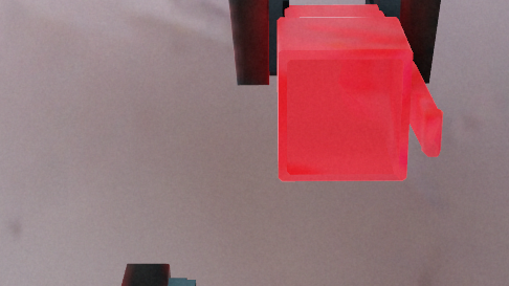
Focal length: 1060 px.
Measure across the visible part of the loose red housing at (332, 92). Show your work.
Physical size ≈ 1.9 cm
Opposite edges: (277, 92), (429, 92)
Size in pixels = 429 − 277 = 152 px
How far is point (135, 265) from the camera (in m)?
0.118
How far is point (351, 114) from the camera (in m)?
0.151
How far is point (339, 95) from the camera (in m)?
0.150
